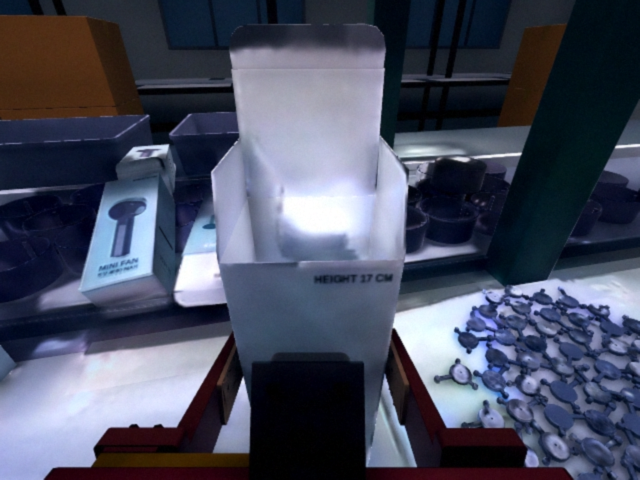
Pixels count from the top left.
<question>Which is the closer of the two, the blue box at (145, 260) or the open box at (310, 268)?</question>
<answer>open box</answer>
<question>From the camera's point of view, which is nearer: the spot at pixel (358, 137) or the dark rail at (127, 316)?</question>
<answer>spot at pixel (358, 137)</answer>
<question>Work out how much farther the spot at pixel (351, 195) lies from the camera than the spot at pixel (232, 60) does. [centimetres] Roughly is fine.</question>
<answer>3</answer>
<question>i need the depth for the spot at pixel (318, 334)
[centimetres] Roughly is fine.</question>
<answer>13</answer>
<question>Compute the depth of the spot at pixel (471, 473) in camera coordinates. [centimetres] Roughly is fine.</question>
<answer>8</answer>
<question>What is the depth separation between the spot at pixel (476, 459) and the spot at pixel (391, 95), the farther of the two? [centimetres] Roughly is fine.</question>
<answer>53</answer>
